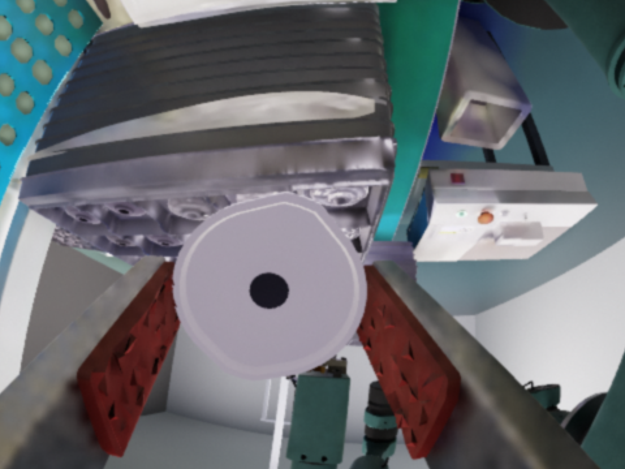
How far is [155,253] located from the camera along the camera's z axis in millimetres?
327

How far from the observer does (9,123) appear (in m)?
0.153

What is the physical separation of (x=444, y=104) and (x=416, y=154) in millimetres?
522

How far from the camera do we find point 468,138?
86.3 centimetres

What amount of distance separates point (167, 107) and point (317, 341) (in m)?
0.202

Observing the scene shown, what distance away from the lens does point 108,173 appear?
18.9 cm

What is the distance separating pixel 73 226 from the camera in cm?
25.9

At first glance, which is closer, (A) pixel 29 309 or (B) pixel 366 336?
(B) pixel 366 336

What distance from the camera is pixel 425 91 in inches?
12.87

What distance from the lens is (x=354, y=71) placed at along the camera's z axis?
0.664 ft

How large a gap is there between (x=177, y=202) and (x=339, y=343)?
194mm

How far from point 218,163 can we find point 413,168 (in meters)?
0.360

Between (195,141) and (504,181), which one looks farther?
(504,181)

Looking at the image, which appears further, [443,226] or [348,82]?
[443,226]

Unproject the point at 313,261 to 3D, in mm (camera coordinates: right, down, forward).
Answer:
(0, 6, 69)

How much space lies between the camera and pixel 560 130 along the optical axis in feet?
4.313

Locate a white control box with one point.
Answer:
[452, 201]

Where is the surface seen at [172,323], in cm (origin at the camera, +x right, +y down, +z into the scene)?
(-2.9, 1.9, 6.3)
